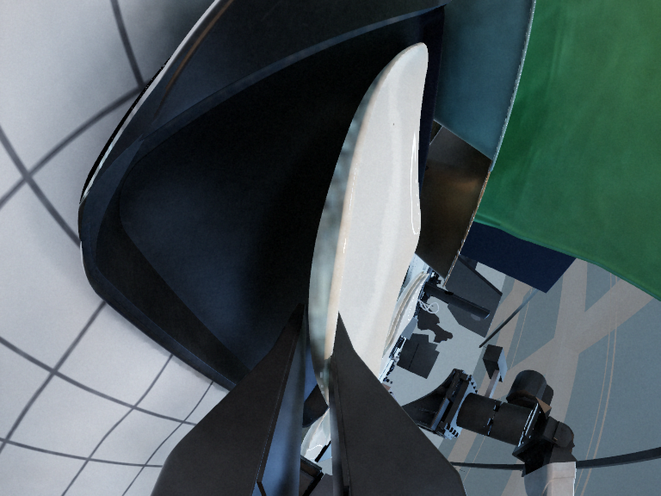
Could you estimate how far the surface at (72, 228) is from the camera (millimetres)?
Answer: 65mm
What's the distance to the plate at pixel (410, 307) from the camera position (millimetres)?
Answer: 853mm
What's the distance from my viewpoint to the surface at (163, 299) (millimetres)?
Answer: 96mm
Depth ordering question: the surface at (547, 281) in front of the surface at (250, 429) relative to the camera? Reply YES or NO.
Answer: NO
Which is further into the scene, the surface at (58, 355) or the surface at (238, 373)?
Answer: the surface at (238, 373)
